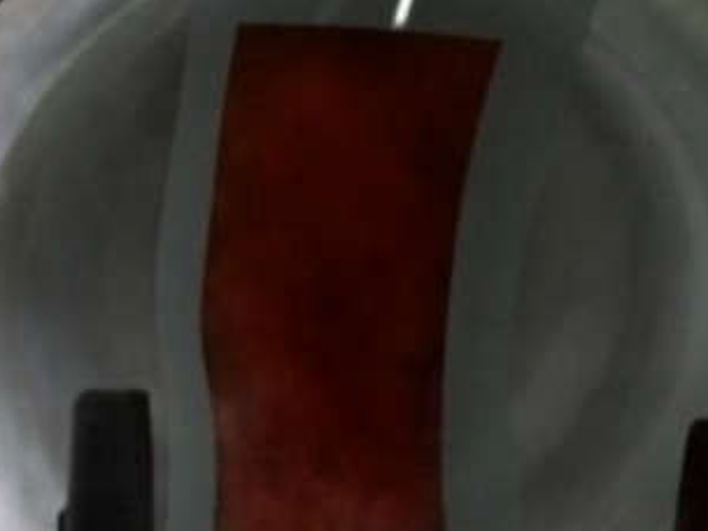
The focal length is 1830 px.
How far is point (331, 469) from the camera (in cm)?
21.9
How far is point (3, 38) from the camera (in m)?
0.17
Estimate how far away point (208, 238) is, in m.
0.21
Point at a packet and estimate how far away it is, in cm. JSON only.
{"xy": [320, 432], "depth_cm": 21.9}
